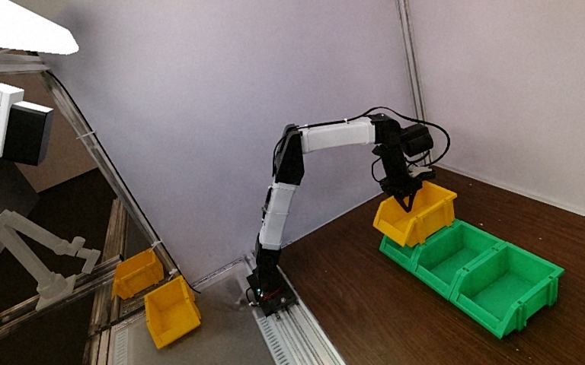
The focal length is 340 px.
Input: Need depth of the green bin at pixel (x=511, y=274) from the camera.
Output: About 78 cm.
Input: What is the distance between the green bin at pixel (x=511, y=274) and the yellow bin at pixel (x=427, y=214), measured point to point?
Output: My estimate is 22 cm.
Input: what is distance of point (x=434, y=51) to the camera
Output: It's roughly 111 cm from the lens.
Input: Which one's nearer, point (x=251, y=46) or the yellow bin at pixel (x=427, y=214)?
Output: Pretty sure it's the yellow bin at pixel (x=427, y=214).
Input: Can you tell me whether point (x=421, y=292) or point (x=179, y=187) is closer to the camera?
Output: That's point (x=421, y=292).
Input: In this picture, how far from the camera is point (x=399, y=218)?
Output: It's roughly 93 cm from the lens.
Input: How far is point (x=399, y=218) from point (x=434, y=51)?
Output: I'd say 58 cm.
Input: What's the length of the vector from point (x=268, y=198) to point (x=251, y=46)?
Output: 46 cm
